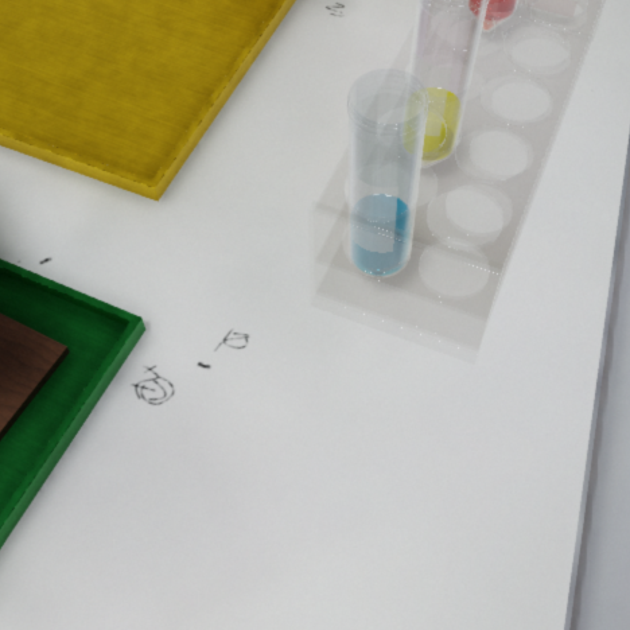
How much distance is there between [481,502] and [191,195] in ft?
0.687

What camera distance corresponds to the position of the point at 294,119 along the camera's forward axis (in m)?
0.481

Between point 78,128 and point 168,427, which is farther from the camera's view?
point 78,128

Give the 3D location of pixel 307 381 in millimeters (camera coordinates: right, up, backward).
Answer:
(-3, -30, -399)

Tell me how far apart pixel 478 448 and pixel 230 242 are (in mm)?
156

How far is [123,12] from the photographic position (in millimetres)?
521

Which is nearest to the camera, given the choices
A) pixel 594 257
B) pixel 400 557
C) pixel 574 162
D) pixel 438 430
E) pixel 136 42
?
pixel 400 557

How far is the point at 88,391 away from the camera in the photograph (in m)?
0.385

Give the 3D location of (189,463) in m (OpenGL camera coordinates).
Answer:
(-0.053, -0.062, -0.379)

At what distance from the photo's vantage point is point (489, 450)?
1.249 ft

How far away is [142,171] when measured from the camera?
1.499 feet

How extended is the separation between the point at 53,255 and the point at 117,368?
76 mm

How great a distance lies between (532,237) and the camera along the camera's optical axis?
43.8 centimetres

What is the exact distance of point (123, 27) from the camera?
20.23 inches

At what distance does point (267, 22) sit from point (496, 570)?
325mm

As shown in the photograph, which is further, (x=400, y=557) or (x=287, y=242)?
(x=287, y=242)

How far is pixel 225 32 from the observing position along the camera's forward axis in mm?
511

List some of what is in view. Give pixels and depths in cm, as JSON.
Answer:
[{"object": "yellow tray", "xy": [116, 98], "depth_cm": 48.4}, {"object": "clear test tube rack", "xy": [462, 260], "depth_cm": 34.2}]
